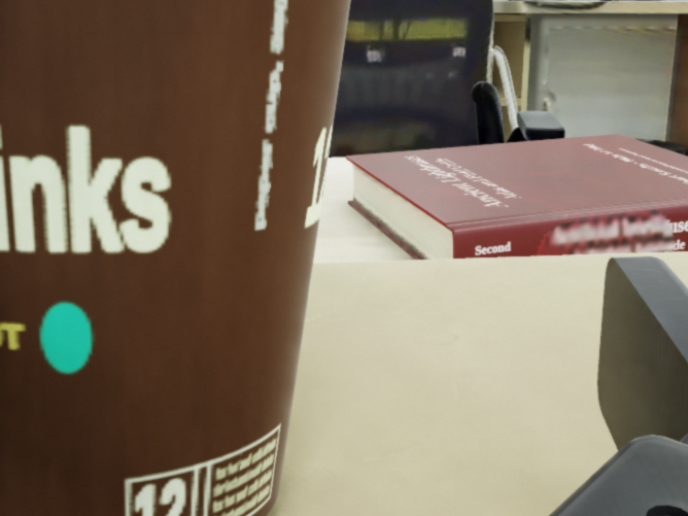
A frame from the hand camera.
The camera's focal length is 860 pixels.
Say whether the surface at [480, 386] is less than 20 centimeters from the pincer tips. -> yep
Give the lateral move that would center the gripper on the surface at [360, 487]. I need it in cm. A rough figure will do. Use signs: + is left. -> -1
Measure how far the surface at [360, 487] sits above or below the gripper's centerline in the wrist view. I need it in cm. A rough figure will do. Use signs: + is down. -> 5
